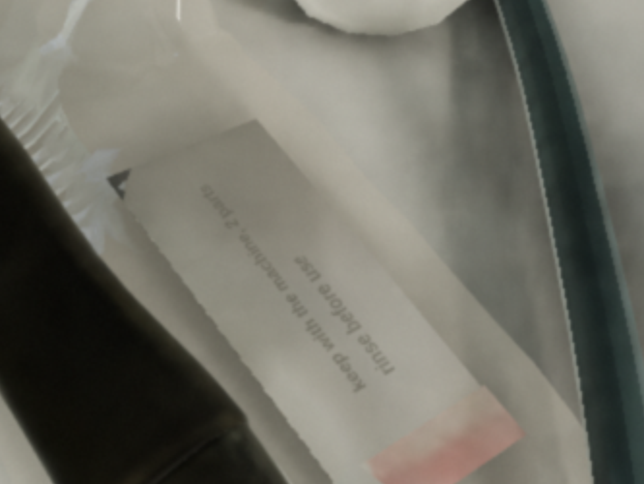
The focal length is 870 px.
**How far away does the point at 588,202 sit from the point where this was shot? (in centimetres)**
Approx. 13.6 cm.

**Where along the depth axis is the point at 87,308, counting from the camera? (in centimetres)**
Approx. 10.2 cm.

**Which one is closer up, the point at 55,326 or the point at 590,333?**
The point at 55,326.

**Give me the range from the camera to the point at 180,417. (in centimetres)**
Approx. 9.3 cm.

**So is the point at 621,417 further from the camera than 9 cm, would you say?**
Yes.

